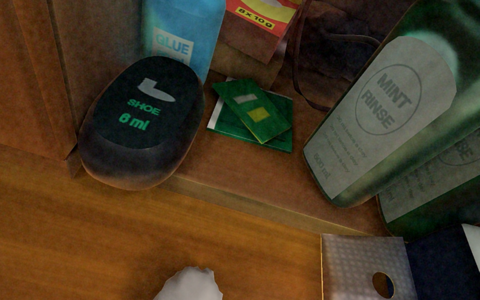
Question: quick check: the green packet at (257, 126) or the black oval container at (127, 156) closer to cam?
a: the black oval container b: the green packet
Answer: a

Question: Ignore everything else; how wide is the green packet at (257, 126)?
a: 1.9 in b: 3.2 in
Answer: b

